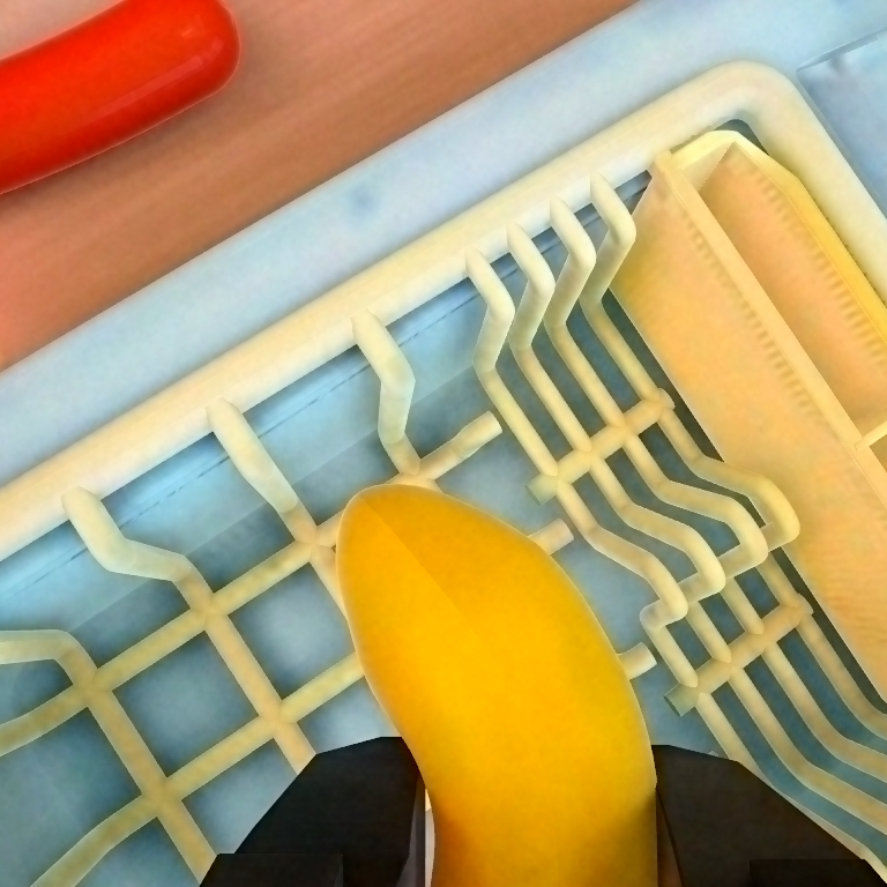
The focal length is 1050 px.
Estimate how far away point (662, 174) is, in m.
0.169
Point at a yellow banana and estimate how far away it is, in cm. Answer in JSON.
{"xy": [539, 809], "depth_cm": 11.6}
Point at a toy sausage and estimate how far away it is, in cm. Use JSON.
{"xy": [123, 94], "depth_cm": 22.8}
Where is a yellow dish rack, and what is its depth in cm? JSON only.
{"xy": [857, 447], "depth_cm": 16.5}
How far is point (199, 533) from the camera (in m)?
0.198
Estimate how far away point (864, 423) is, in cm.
17.6
